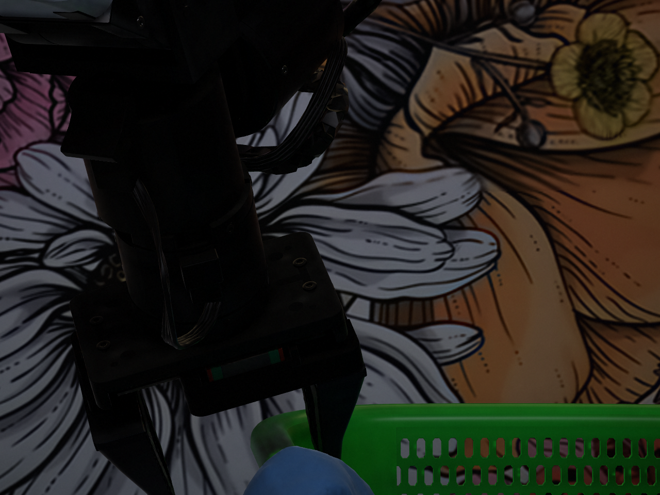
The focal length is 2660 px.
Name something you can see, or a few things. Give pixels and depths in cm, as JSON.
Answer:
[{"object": "green plastic basket", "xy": [459, 421], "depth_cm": 119.7}]

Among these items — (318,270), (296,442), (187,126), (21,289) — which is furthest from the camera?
(21,289)

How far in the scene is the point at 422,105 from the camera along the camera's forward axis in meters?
1.41

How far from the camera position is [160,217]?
3.254 feet

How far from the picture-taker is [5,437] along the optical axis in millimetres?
1400

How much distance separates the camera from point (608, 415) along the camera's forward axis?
120.6cm

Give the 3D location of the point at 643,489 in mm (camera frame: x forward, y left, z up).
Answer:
(1204, -142, -109)

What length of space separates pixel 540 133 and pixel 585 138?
0.97 inches

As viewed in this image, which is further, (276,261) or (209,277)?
(276,261)

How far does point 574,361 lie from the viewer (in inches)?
56.36

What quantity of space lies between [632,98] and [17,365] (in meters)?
0.36

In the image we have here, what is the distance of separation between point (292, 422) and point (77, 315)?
0.14 metres

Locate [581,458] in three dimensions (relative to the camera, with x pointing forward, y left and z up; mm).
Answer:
(1202, -114, -95)

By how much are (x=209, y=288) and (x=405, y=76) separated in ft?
1.40

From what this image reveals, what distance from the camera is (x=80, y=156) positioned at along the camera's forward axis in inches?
38.01

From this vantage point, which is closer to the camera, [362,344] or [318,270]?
[318,270]

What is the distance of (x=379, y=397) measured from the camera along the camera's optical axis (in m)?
1.42

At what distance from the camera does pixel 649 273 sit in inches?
56.38
